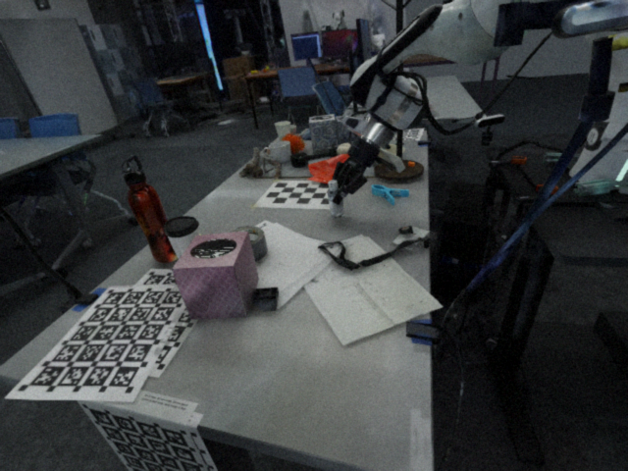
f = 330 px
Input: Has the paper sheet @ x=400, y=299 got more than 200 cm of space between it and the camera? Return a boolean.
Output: false
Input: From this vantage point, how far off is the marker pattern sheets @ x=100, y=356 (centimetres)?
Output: about 60.0 cm
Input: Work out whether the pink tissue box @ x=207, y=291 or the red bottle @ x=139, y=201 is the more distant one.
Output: the red bottle
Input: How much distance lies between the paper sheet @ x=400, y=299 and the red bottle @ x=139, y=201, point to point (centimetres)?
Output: about 60.7 cm
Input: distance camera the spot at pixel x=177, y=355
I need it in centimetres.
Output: about 59.0 cm
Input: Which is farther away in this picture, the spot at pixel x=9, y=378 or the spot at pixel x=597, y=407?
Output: the spot at pixel x=597, y=407
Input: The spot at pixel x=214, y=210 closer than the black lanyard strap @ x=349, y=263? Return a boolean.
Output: false
